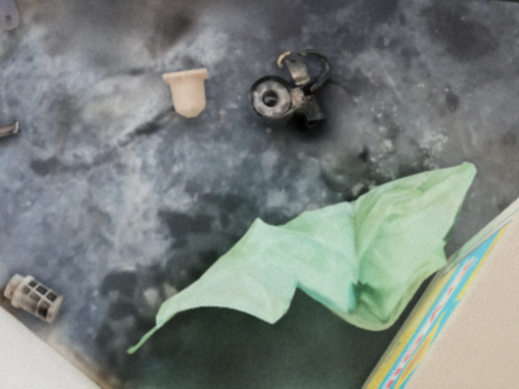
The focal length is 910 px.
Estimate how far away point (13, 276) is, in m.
0.815
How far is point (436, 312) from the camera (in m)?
0.625
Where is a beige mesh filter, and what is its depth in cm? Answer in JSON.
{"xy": [22, 294], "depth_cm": 80.5}
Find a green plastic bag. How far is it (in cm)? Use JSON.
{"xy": [361, 247], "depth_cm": 79.4}
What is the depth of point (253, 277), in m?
0.728
